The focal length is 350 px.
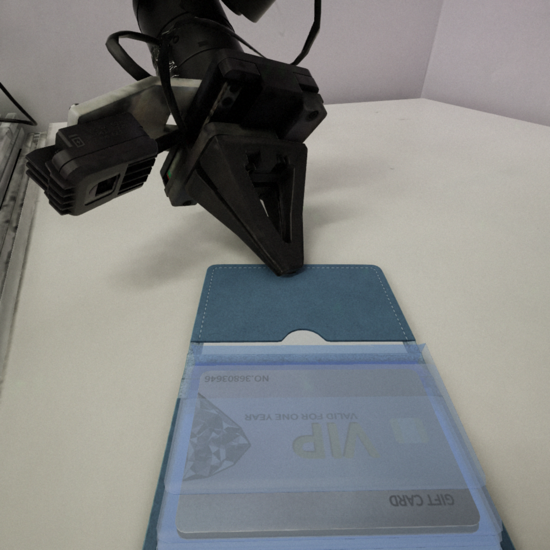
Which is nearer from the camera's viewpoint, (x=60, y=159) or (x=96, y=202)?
(x=60, y=159)

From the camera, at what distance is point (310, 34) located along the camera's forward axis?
0.229m

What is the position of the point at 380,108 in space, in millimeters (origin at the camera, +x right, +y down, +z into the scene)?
(194, -306, 644)

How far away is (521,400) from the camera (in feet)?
0.468

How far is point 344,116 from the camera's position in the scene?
581 millimetres

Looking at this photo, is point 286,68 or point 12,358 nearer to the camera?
point 12,358

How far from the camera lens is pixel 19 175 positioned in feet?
1.178

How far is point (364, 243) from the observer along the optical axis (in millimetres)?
243

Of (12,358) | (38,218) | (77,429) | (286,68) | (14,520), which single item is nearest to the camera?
(14,520)

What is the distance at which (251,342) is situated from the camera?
162 millimetres

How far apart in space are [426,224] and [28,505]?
0.273 metres

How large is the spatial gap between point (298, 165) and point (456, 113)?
1.840ft

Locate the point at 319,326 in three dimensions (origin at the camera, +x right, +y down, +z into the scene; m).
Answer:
(0.022, 0.025, 0.170)

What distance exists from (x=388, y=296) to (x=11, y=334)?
19.0 centimetres

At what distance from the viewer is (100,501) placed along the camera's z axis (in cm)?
11.0

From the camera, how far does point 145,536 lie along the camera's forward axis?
10.0 centimetres

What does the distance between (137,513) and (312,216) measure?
8.61 inches

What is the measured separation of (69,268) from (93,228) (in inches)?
2.06

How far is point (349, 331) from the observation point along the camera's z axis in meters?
0.168

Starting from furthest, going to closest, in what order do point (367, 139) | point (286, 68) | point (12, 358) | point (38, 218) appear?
1. point (367, 139)
2. point (38, 218)
3. point (286, 68)
4. point (12, 358)

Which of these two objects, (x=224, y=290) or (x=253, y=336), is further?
(x=224, y=290)

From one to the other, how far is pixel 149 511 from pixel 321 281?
13.3 centimetres

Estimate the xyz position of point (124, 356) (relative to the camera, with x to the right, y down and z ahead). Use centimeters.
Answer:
(-6.8, 3.7, 15.7)
